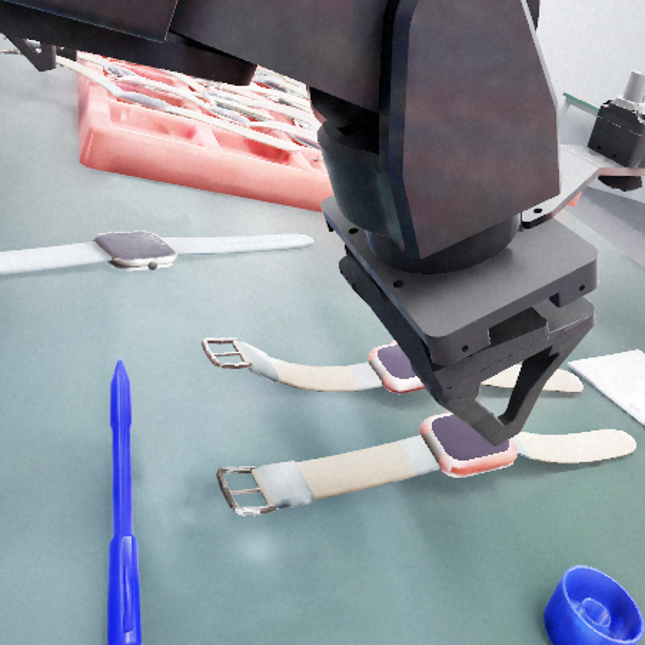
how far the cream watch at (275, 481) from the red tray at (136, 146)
32.5 cm.
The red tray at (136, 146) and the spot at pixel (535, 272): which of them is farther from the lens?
The red tray at (136, 146).
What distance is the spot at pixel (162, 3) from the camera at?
12.5 cm.
